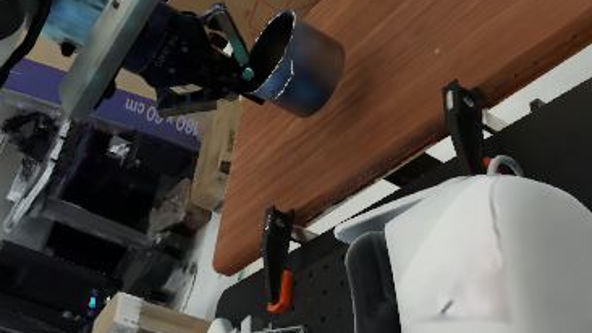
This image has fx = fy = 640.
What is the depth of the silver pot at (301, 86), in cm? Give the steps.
True span: about 8.6 cm
Edge pixels: (275, 104), (314, 27)
Span in pixels = sqrt((314 - 275)^2 + (104 - 27)^2) = 86 px
Distance from the camera = focal length * true span / span in pixels = 640 * 8.6 / 86 = 64.0 cm
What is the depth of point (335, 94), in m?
0.731
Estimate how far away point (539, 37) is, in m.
0.484
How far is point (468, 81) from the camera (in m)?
0.534
